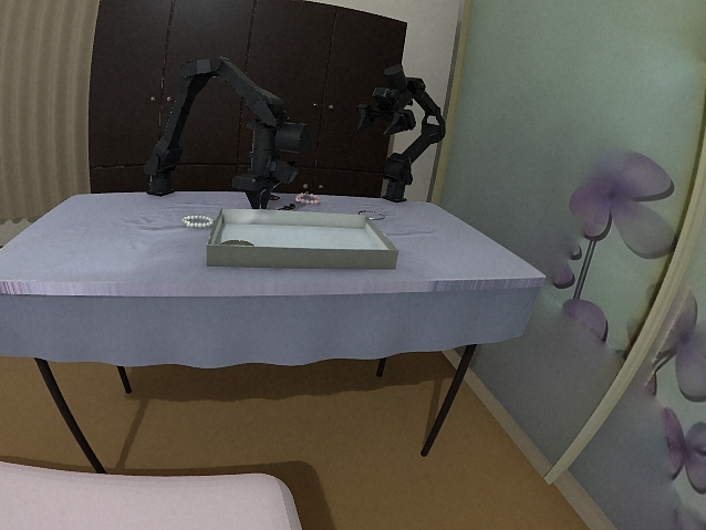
Query: In this picture, how far from the camera is the grey open tray at <341, 241>?
(1) 11 centimetres
(2) 38 centimetres
(3) 72 centimetres
(4) 21 centimetres
Result: 3
Query: Work out which of pixel <542, 318> and pixel <218, 179> is closer to the camera.
(1) pixel <218, 179>
(2) pixel <542, 318>
Result: 2
Query: Which has the larger distance to the camera, pixel <518, 512> or pixel <672, 51>?
(1) pixel <672, 51>
(2) pixel <518, 512>
Result: 2
Query: How far does pixel <139, 183> lie from the point of view of this shot?
(1) 97 centimetres
(2) 264 centimetres
(3) 436 centimetres
(4) 160 centimetres
Result: 4
